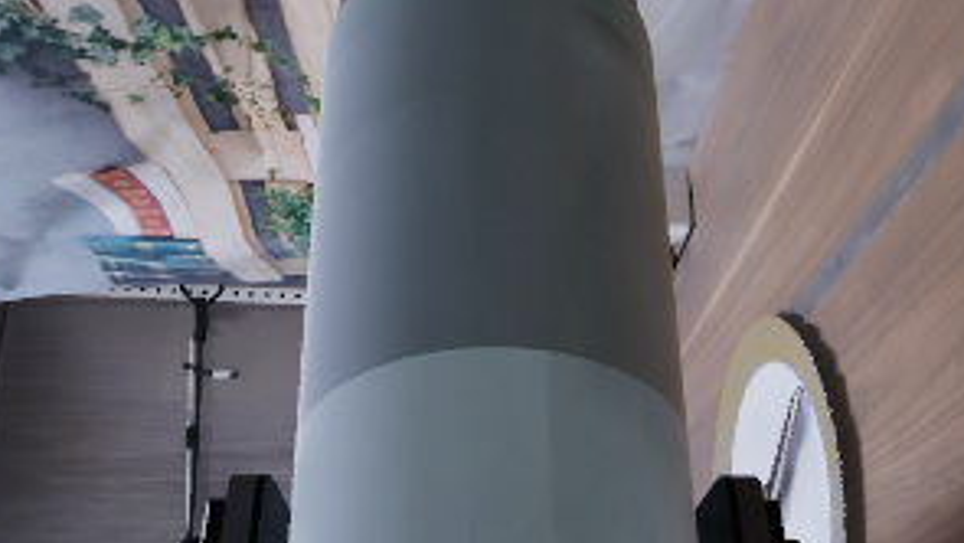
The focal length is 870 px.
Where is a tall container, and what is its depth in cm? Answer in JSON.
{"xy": [485, 446], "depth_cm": 13.2}
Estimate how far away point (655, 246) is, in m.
0.17
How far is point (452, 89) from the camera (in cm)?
17.6
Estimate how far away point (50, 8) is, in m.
0.68
